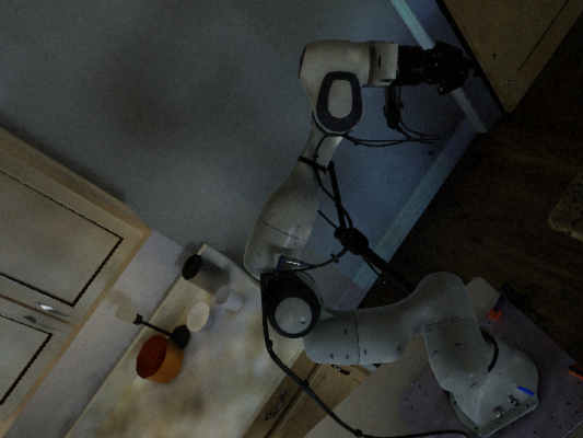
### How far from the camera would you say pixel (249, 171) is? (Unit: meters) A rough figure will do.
approximately 2.3 metres

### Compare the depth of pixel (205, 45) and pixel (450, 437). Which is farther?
pixel (205, 45)

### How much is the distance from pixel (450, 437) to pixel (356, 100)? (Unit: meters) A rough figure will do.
approximately 0.9 metres

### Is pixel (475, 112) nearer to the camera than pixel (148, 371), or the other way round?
pixel (148, 371)

